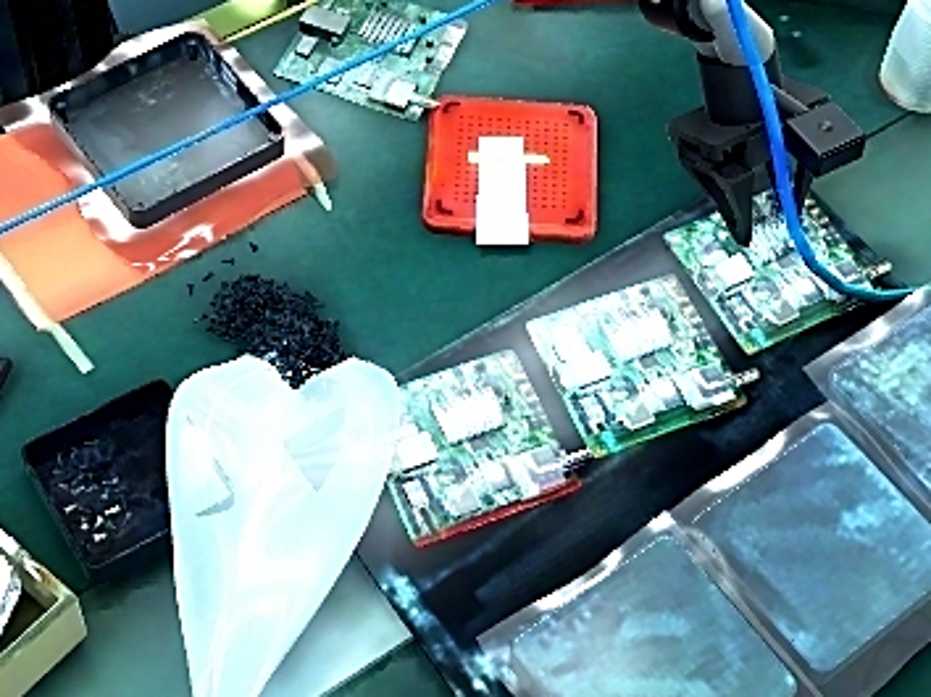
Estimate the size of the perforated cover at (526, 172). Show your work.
Actual size: about 12.8 cm
Endpoints: (426, 165), (596, 178)
Size in the image = sqrt((596 - 426)^2 + (178 - 165)^2) = 170 px
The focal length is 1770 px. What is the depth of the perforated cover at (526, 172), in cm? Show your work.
Distance from the camera = focal length * actual size / size in the image = 1770 * 12.8 / 170 = 133.3 cm
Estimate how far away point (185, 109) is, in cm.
134.5
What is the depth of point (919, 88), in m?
1.379
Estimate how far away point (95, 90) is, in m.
1.340
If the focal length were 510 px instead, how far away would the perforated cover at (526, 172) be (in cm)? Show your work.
Distance from the camera = focal length * actual size / size in the image = 510 * 12.8 / 170 = 38.4 cm
